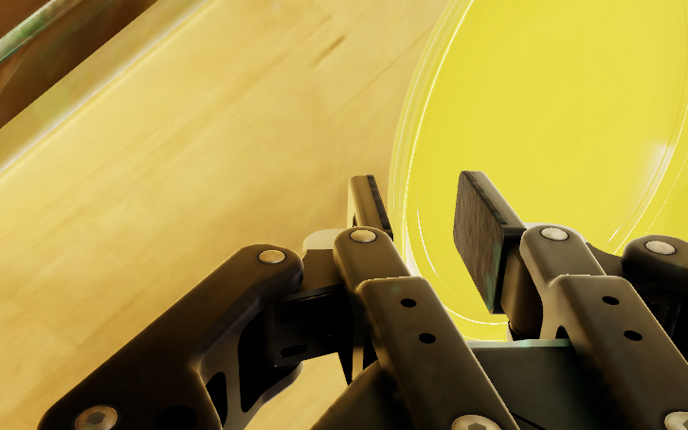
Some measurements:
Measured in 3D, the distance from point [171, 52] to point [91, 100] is 0.021 meters.
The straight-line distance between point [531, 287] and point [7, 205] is 0.111 meters.
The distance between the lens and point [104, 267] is 0.149 meters.
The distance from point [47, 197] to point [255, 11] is 0.064 meters.
